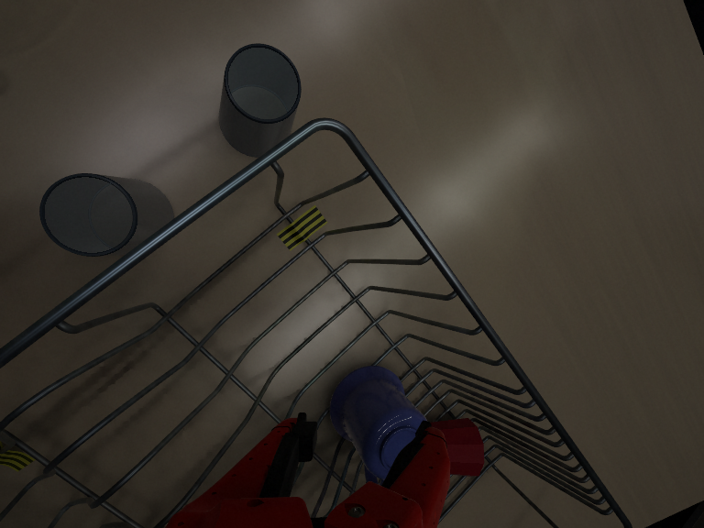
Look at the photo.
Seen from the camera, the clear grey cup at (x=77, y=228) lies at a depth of 6 inches.
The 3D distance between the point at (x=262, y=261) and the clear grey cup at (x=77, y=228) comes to 4 inches.
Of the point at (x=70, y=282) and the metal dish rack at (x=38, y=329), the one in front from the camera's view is the metal dish rack at (x=38, y=329).
